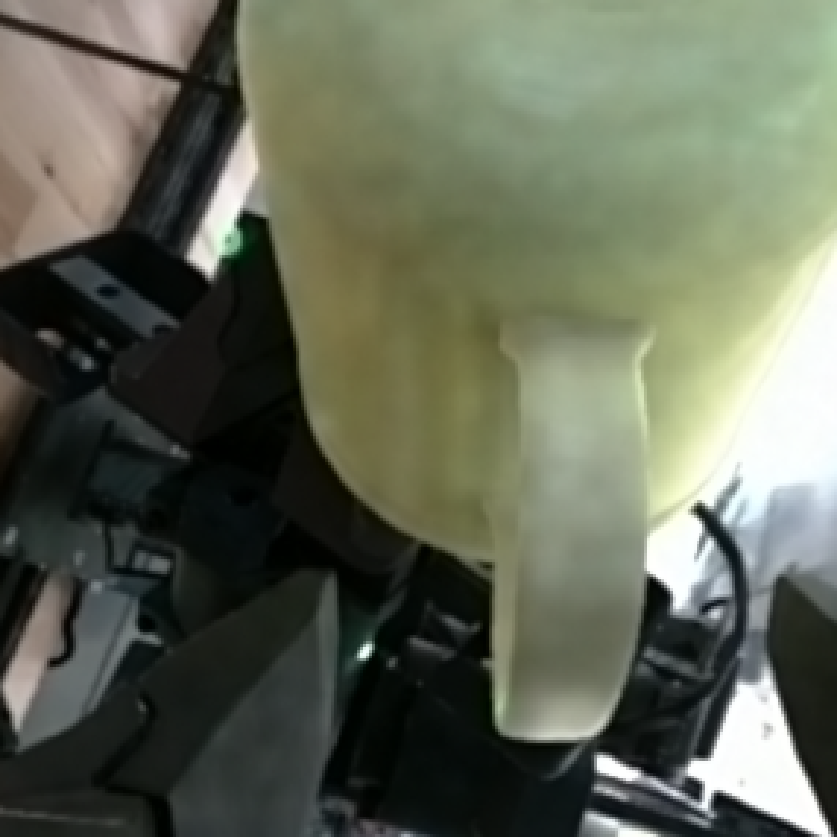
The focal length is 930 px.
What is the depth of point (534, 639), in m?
0.095
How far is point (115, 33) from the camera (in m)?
0.510
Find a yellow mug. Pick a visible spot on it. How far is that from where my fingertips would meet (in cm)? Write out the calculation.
Where the fingertips would meet: at (553, 614), depth ≈ 11.3 cm
Yellow mug: at (642, 153), depth ≈ 8.8 cm
Ahead = object depth - fingertip depth = 8.8 - 11.3 = -2.5 cm
Right of the fingertips ≈ 0.7 cm
Down from the fingertips ≈ -4.8 cm
Total distance = √(ahead² + right² + down²) = √((-2.5)² + 0.7² + (-4.8)²) = 5.5 cm
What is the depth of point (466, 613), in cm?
21.3
